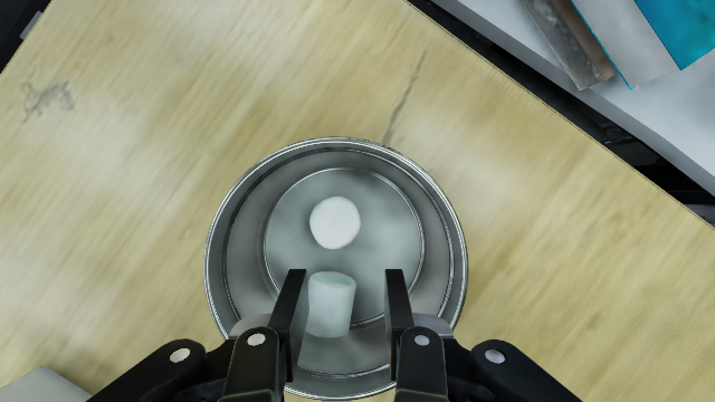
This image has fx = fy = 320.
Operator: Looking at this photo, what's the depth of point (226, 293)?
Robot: 0.152 m
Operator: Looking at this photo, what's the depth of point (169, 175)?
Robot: 0.224 m
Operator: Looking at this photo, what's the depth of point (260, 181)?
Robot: 0.152 m
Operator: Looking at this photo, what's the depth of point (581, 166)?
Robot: 0.223 m
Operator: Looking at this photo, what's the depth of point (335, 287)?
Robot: 0.181 m
